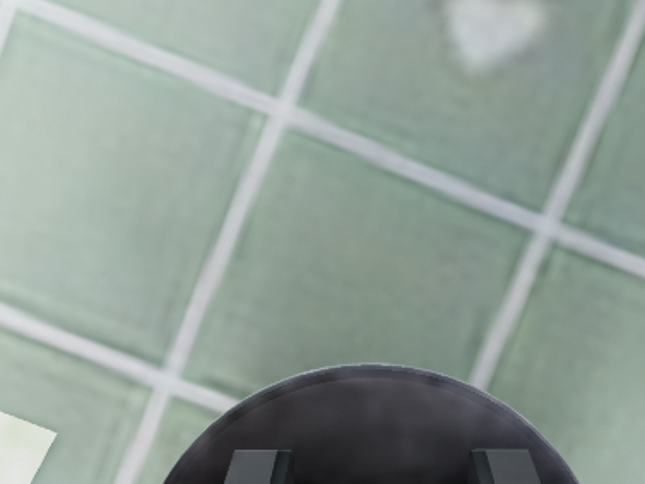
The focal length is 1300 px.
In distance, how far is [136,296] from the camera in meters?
0.223

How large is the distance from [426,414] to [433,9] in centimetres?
8.9

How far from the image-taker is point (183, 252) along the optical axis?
0.731 feet

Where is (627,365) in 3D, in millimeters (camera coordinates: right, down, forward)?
(53, 21, 223)

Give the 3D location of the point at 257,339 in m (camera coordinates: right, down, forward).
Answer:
(-0.011, 0.017, 0.223)

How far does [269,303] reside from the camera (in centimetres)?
22.3

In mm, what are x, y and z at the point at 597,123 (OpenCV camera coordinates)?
(47, -20, 222)

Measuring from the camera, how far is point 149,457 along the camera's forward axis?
8.78 inches

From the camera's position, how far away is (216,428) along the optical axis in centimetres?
15.9

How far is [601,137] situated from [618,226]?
1.5 centimetres

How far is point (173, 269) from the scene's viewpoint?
223 mm

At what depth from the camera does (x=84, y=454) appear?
22.3cm

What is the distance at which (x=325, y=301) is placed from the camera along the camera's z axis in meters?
0.223

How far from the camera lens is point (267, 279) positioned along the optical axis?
22.3cm
